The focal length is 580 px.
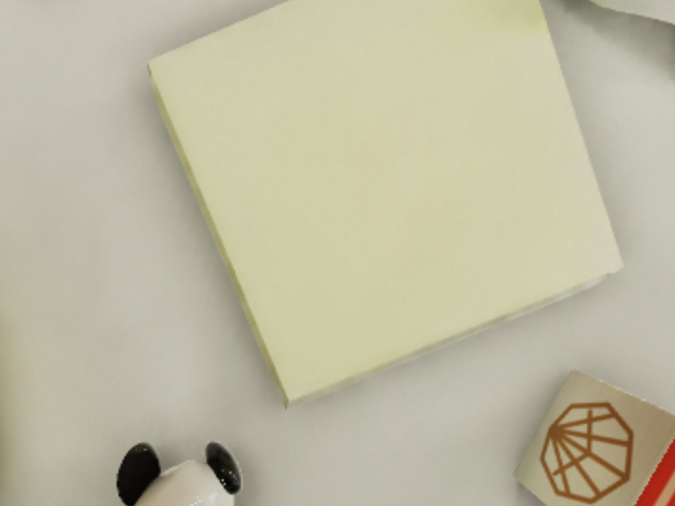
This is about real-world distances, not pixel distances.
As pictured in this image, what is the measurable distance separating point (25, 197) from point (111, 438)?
0.200 feet

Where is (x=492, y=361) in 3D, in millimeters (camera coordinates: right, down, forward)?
(34, 26, 153)

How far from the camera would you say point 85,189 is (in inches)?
4.81

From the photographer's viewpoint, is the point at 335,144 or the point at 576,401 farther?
the point at 576,401

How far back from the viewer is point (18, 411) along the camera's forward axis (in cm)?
12.5

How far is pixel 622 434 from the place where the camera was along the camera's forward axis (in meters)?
0.138

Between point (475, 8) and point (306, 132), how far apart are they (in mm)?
41

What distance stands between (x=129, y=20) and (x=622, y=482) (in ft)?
0.452

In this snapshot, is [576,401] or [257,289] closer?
[257,289]

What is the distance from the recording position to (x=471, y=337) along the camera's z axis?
15.1cm

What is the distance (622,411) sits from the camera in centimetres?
14.0

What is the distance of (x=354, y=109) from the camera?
0.406ft

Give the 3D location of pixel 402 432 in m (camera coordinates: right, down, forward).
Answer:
(0.014, 0.043, 0.150)

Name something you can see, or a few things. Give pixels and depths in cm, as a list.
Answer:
- toy panda (201, 495): 11.3 cm

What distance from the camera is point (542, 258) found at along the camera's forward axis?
0.139m

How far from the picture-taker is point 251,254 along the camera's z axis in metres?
0.123

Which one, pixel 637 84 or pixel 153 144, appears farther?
pixel 637 84
